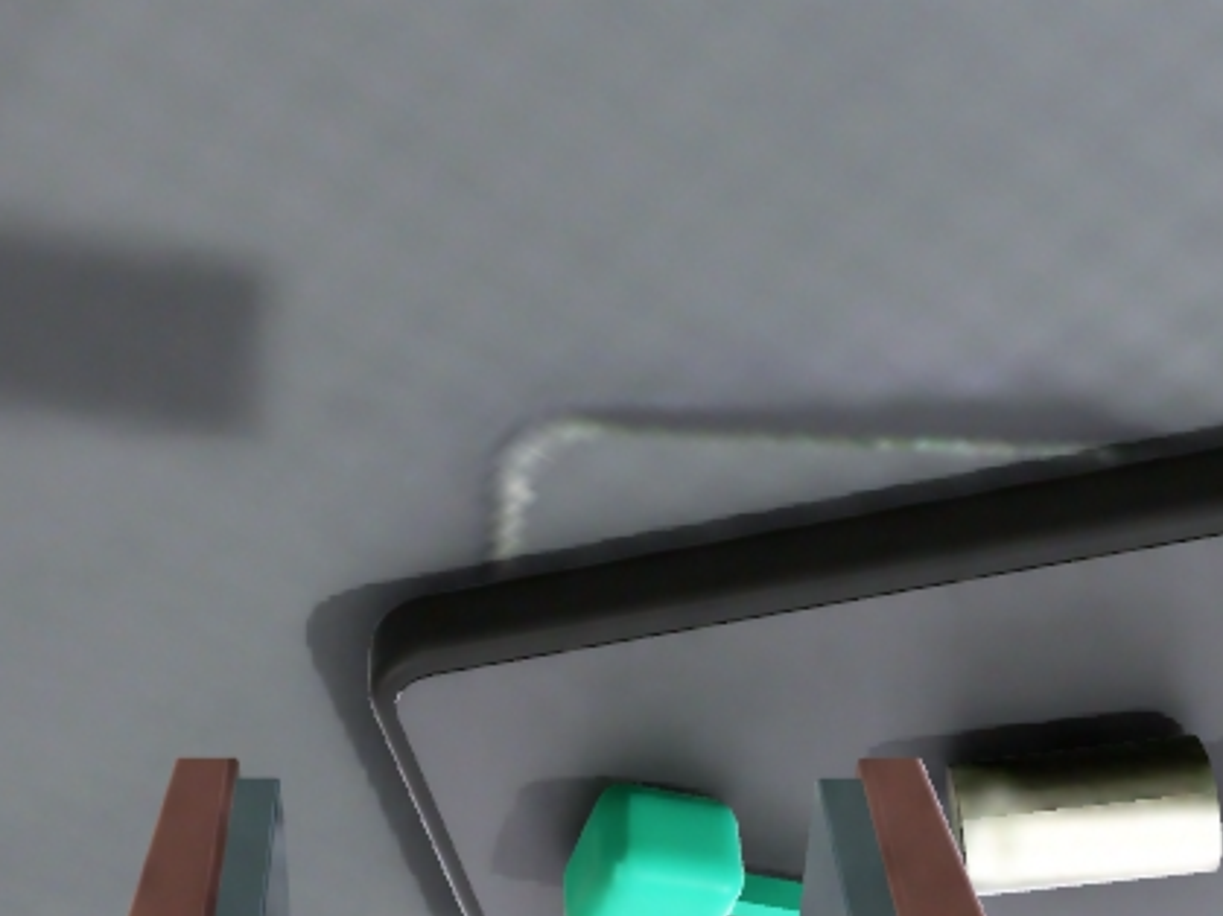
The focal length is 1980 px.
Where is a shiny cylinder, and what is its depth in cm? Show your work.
Pixel: (1151, 780)
Endpoints: (1077, 750), (1091, 883)
Apparent size = √((1091 − 1077)² + (883 − 750)²) = 134 px
True size ≈ 1.4 cm
Depth = focal length × true size ÷ apparent size = 1980 × 1.4 ÷ 134 = 20.7 cm
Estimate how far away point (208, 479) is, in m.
0.199
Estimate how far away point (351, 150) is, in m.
0.172
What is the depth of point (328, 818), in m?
0.237
